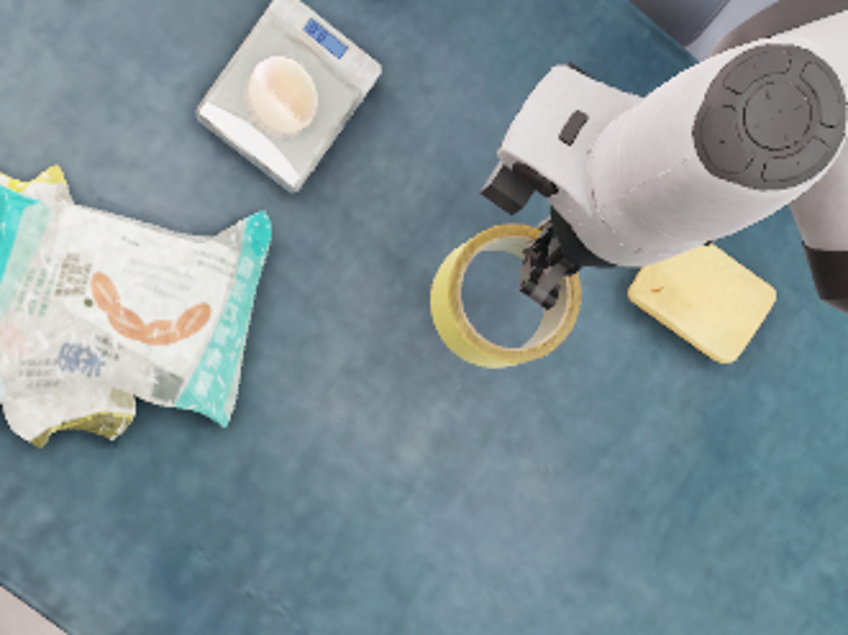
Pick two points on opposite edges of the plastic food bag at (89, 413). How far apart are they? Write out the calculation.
Actual size ~ 10.3 cm
Edge pixels: (7, 423), (135, 408)
Size in pixels = sqrt((135 - 7)**2 + (423 - 408)**2) = 129 px
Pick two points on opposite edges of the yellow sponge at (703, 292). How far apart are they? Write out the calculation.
Actual size ~ 7.9 cm
Edge pixels: (675, 332), (730, 256)
Size in pixels = sqrt((730 - 675)**2 + (332 - 256)**2) = 94 px
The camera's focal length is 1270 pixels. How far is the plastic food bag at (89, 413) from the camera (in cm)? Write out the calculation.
Depth = focal length * actual size / size in pixels = 1270 * 10.3 / 129 = 101.4 cm
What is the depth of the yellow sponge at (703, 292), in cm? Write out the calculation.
Depth = focal length * actual size / size in pixels = 1270 * 7.9 / 94 = 106.7 cm
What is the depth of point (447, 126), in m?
1.063
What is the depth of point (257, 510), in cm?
105.7
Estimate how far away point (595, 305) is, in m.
1.083
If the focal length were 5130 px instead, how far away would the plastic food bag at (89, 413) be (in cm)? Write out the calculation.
Depth = focal length * actual size / size in pixels = 5130 * 10.3 / 129 = 409.6 cm
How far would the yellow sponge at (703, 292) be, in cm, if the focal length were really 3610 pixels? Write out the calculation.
Depth = focal length * actual size / size in pixels = 3610 * 7.9 / 94 = 303.4 cm
